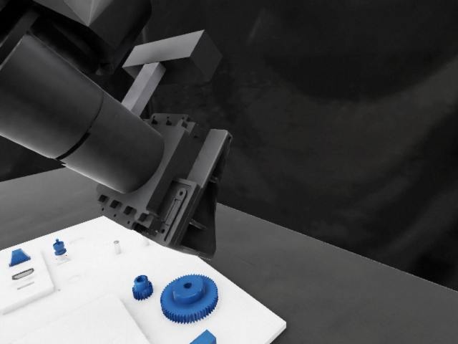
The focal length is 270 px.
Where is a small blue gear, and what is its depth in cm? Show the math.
Location: (145, 287)
Edge pixels: (132, 288), (152, 288)
Size in the image = 152 - 132 = 20 px
Physical size ~ 2.2 cm
Depth = focal length * physical size / size in the image = 270 * 2.2 / 20 = 29.7 cm
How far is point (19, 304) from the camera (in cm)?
29.9
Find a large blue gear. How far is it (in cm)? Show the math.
Location: (184, 307)
Edge pixels: (160, 302), (218, 295)
Size in the image = sqrt((218 - 160)**2 + (302 - 295)**2) = 58 px
Physical size ~ 6.1 cm
Depth = focal length * physical size / size in the image = 270 * 6.1 / 58 = 28.4 cm
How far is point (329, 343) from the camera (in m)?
0.25
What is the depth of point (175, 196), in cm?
20.3
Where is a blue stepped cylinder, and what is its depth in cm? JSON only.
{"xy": [57, 247], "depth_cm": 36.8}
